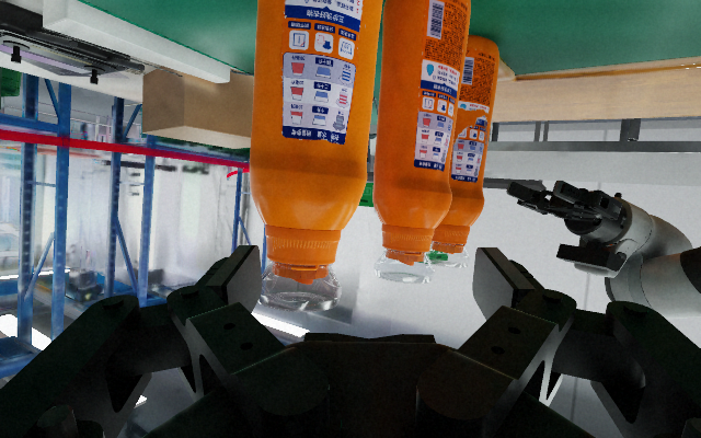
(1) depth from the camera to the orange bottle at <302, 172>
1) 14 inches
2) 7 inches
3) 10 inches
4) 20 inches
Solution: 3) 10 inches
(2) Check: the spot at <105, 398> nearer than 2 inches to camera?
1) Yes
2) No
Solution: 2) No
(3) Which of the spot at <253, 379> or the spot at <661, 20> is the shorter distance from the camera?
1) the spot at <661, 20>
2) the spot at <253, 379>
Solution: 2) the spot at <253, 379>
